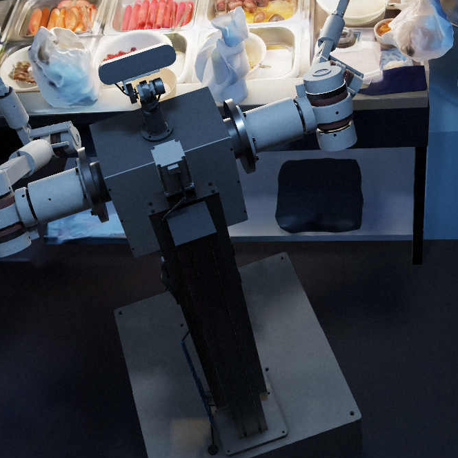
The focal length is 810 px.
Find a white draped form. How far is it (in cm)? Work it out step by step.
Pixel: (225, 57)
Edges: (197, 55), (246, 55)
Span in the image = 246 - 197 = 49 px
Actual span ~ 14.8 cm
Depth = focal length * actual span / span in the image = 810 * 14.8 / 49 = 244.7 cm
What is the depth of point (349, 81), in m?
2.097
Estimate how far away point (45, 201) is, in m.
1.675
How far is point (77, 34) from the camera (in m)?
2.734
